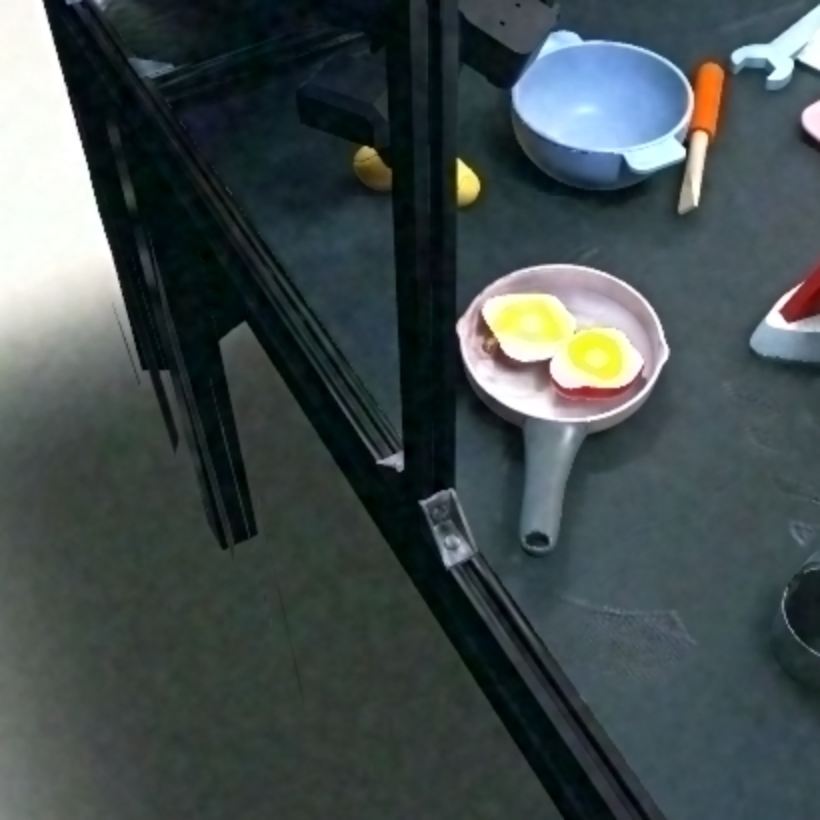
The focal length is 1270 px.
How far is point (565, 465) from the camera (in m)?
0.67
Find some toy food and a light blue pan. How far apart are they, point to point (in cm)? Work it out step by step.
Toy food: at (613, 377), depth ≈ 72.1 cm
Light blue pan: at (571, 91), depth ≈ 90.3 cm
Offset across the image ≈ 19.7 cm
Depth offset = 90.3 − 72.1 = 18.2 cm
Distance = √(offset across the image² + depth offset²) = √(19.7² + 18.2²) = 26.8 cm
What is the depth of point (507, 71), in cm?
73.1
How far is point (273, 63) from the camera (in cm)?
97.8
